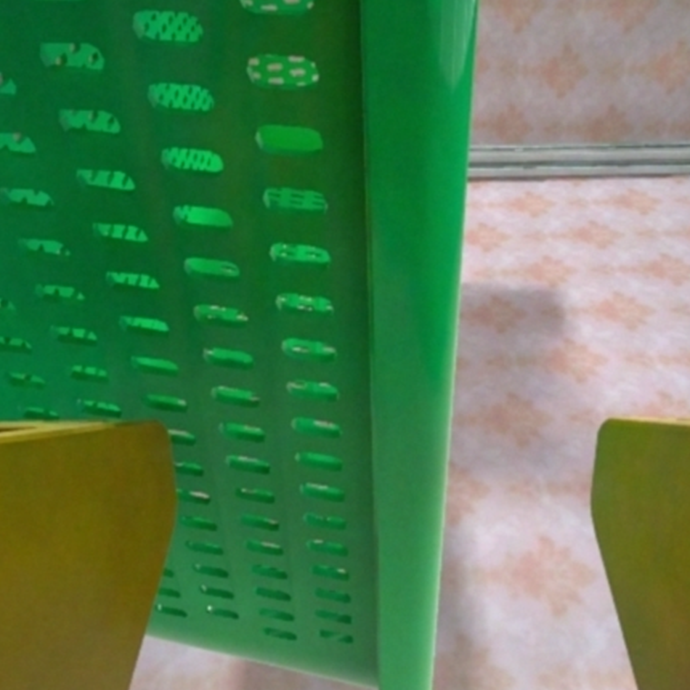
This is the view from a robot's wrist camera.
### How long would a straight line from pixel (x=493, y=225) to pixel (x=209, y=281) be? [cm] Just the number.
75.7

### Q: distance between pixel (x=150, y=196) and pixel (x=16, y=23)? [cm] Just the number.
2.2

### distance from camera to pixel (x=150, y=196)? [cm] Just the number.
9.1

